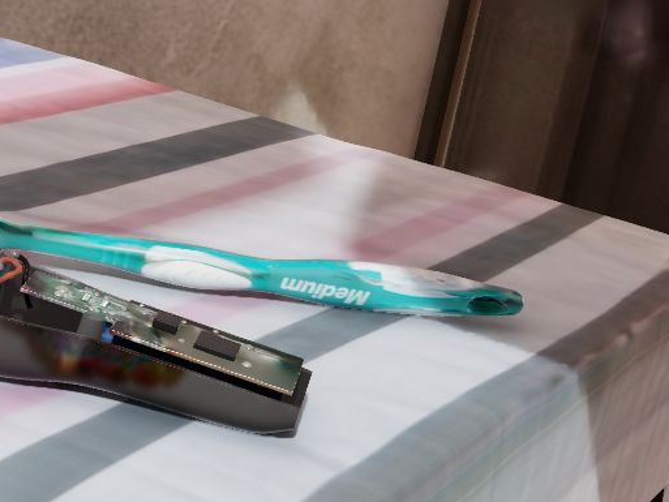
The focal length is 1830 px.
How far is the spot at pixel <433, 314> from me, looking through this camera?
About 52.7 cm.

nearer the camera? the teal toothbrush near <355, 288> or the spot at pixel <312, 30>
The teal toothbrush near <355, 288>, it seems.

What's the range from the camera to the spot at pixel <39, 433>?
It's roughly 39.4 cm from the lens.

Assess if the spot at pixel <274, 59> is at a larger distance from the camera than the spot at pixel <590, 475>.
yes

